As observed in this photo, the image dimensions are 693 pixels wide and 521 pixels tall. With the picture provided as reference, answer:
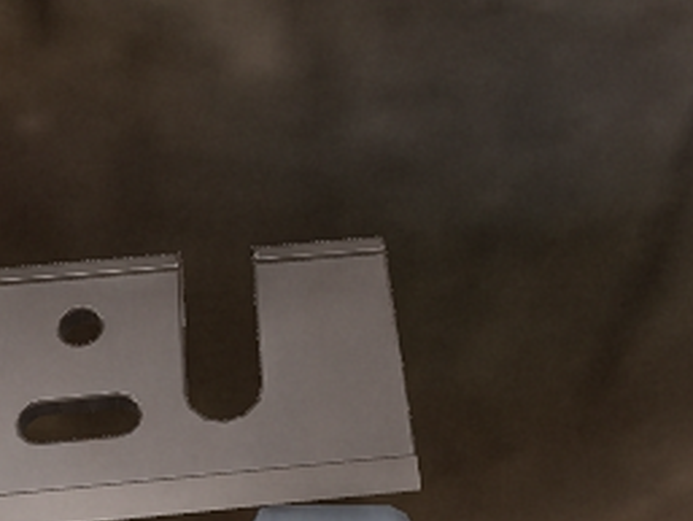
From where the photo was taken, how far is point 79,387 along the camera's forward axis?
0.137m

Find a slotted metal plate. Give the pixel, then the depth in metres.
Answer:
[341,414], 0.135 metres

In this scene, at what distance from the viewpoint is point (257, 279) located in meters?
0.144

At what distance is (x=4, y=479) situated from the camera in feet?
0.430

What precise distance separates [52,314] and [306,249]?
27mm

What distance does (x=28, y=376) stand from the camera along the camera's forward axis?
0.450ft

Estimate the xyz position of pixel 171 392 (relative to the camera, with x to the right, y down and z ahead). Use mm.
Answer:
(-17, 13, 136)

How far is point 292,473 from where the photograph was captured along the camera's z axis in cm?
13.2

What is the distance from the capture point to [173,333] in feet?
0.460

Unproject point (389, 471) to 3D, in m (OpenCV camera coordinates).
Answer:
(0.004, 0.020, 0.132)

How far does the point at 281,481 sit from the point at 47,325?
3.0 centimetres

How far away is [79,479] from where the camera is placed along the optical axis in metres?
0.131

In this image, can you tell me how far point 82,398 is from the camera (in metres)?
0.136

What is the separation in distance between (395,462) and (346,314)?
0.057 feet
